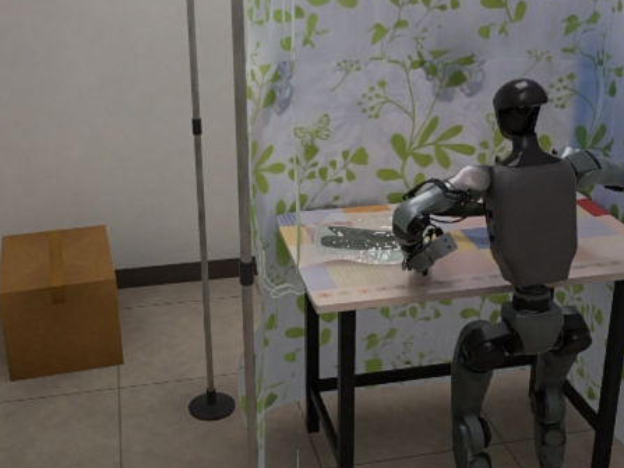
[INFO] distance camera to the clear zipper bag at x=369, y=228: 2.43 m
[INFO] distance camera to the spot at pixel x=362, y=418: 3.01 m
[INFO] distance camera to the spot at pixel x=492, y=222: 2.12 m
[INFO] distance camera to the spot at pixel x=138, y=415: 3.03 m
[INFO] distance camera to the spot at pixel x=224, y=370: 3.28 m
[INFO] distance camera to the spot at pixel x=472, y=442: 2.32 m
